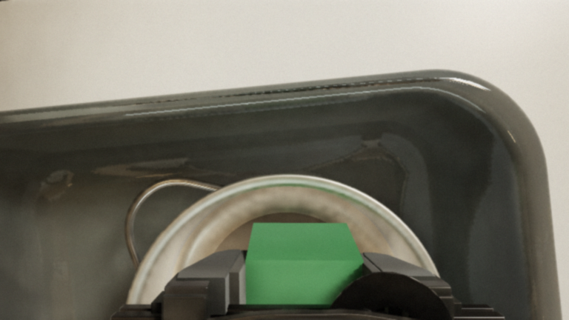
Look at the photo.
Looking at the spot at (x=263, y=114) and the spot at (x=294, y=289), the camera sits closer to the spot at (x=294, y=289).
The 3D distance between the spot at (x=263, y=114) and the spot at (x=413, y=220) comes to 3.8 in.
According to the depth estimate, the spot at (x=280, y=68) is 6.3 in from the camera.
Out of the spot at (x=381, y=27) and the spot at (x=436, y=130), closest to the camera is the spot at (x=381, y=27).
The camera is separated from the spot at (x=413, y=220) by 8.4 in.
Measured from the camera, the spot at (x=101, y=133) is 6.7 in away.
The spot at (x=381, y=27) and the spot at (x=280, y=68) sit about 1.5 in from each other.
